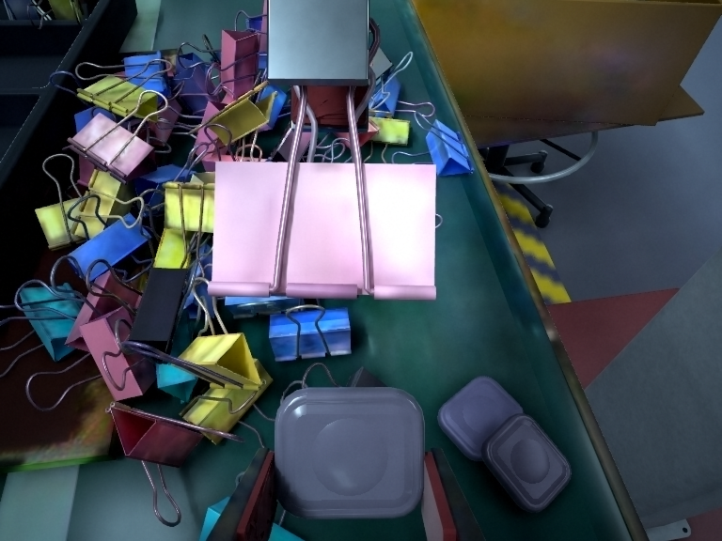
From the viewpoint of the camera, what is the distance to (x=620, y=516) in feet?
0.94

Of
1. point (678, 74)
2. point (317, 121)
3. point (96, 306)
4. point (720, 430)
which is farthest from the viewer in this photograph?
point (678, 74)

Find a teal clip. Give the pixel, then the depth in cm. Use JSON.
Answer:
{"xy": [54, 330], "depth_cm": 31.6}

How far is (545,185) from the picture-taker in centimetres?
149.7

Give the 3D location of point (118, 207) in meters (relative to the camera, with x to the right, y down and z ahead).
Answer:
(-0.181, -0.047, 0.371)

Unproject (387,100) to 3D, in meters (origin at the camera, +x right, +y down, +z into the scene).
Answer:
(0.026, -0.164, 0.478)

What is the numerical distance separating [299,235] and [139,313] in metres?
0.21

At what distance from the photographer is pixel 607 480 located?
0.974 feet

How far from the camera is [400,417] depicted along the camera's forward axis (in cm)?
15.6

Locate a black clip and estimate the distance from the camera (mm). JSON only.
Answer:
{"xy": [162, 302], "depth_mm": 296}

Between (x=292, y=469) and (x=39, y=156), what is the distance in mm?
370

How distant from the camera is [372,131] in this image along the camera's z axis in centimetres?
43.8

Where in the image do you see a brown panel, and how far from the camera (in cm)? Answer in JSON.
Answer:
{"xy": [483, 138], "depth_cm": 97.6}

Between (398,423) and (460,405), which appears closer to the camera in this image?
(398,423)

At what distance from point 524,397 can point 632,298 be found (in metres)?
0.68

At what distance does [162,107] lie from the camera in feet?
1.31

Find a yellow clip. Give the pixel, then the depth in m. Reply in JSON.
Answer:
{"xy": [232, 356], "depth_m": 0.283}

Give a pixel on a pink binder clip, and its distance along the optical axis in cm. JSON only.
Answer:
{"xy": [336, 225], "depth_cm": 11.5}

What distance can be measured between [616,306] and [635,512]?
66.1 cm

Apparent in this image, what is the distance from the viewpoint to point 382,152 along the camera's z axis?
46.1 cm

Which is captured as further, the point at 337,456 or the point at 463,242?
the point at 463,242

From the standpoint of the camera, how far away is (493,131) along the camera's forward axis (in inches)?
38.96
